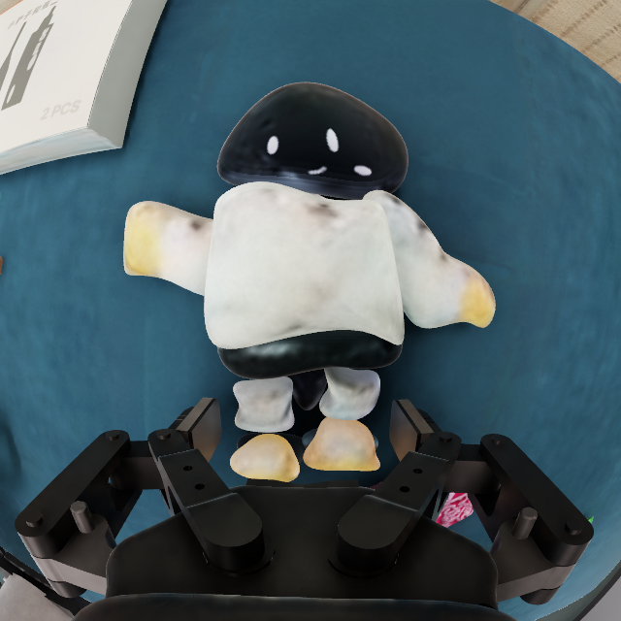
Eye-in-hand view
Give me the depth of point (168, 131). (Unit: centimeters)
Around 15.1 cm.
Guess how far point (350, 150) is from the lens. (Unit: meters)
Around 0.114 m.
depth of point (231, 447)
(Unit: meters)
Around 0.176 m.
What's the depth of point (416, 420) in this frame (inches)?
Around 4.5 in.
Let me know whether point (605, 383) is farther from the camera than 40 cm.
No.
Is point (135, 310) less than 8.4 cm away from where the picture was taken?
No.
